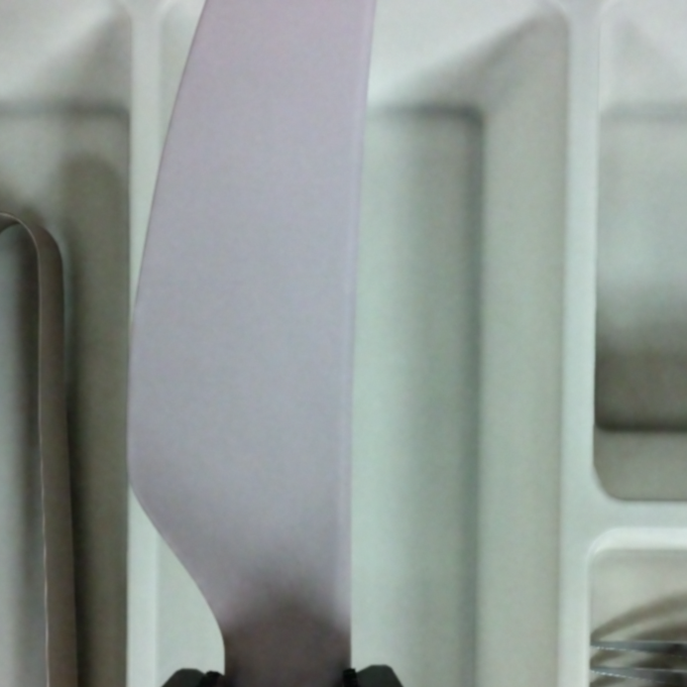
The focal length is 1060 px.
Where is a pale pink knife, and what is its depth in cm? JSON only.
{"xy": [195, 421], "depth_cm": 10.0}
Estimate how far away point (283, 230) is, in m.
0.100
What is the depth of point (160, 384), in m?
0.101
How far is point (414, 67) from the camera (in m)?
0.227
